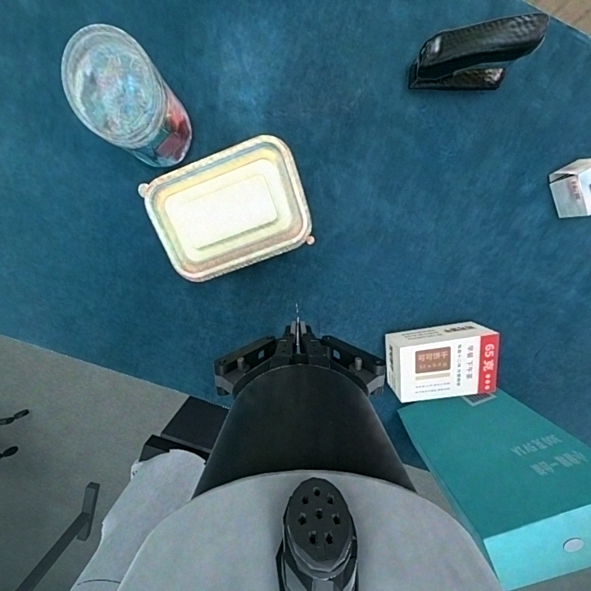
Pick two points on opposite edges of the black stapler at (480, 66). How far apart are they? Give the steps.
True size ≈ 7.7 cm
Endpoints: (474, 24), (484, 90)
Size in pixels = √((484 - 474)² + (90 - 24)²) = 67 px
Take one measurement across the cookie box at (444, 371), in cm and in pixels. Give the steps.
True size ≈ 11.1 cm
Endpoints: (439, 326), (448, 396)
Size in pixels = √((448 - 439)² + (396 - 326)²) = 71 px
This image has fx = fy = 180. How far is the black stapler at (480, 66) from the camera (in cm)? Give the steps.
Depth = focal length × true size / size in pixels = 180 × 7.7 / 67 = 20.7 cm
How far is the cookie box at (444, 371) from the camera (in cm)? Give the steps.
Depth = focal length × true size / size in pixels = 180 × 11.1 / 71 = 28.1 cm
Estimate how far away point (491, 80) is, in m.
0.230
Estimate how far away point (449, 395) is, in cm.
28.3
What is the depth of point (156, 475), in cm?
31.7
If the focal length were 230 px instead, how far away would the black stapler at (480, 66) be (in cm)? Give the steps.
Depth = focal length × true size / size in pixels = 230 × 7.7 / 67 = 26.4 cm
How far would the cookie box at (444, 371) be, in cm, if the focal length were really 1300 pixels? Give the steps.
Depth = focal length × true size / size in pixels = 1300 × 11.1 / 71 = 203.2 cm
